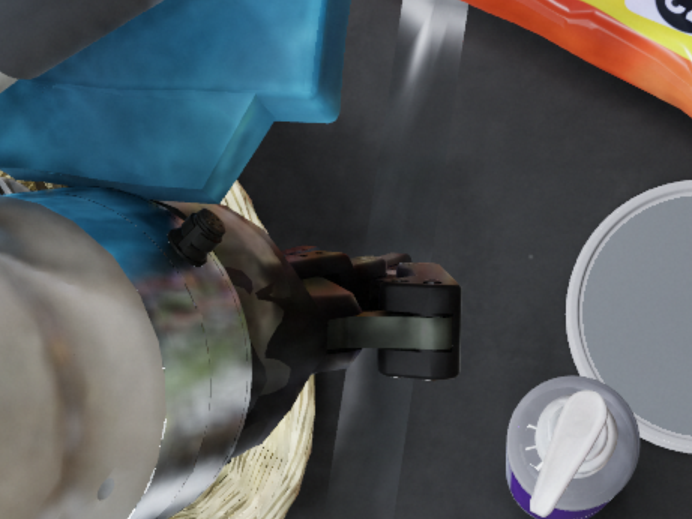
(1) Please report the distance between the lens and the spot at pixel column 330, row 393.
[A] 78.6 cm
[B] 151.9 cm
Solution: A
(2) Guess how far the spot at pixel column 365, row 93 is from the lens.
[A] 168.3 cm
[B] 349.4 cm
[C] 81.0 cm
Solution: C
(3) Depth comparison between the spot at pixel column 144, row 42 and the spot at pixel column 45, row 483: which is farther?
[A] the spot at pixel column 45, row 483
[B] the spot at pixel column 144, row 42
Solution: B
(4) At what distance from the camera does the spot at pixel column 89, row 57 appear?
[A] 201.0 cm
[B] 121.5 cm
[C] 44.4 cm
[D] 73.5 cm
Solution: C
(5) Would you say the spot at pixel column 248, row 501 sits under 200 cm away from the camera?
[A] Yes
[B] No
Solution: A
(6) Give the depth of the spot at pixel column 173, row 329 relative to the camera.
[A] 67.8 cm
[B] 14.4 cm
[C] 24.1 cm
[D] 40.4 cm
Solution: D
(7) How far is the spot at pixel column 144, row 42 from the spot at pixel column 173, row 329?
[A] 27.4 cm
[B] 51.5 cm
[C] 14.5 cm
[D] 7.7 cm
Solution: D
